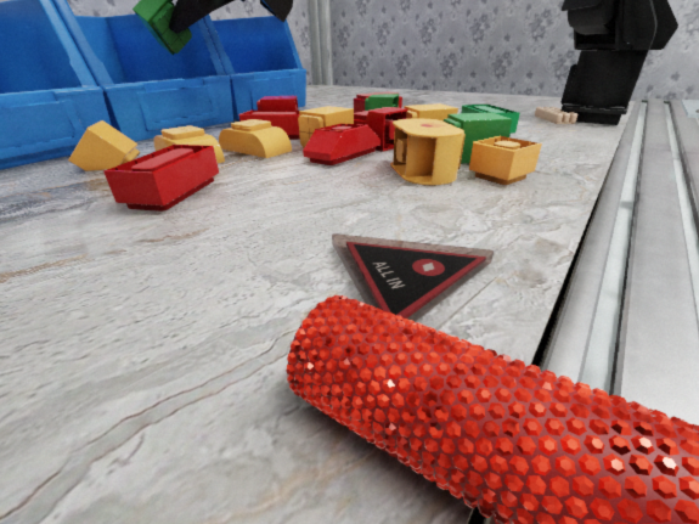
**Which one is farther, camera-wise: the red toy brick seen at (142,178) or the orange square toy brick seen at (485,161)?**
My answer is the orange square toy brick.

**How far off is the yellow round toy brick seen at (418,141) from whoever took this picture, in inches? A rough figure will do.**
About 9 in.

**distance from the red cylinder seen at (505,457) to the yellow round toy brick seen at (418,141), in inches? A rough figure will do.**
approx 8 in

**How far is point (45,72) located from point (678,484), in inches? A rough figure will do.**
About 20 in apart.

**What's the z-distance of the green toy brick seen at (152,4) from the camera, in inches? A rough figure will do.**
Looks like 14 in.

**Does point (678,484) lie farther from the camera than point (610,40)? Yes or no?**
no

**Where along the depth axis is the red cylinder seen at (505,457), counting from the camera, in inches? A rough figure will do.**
Maybe 2 in.

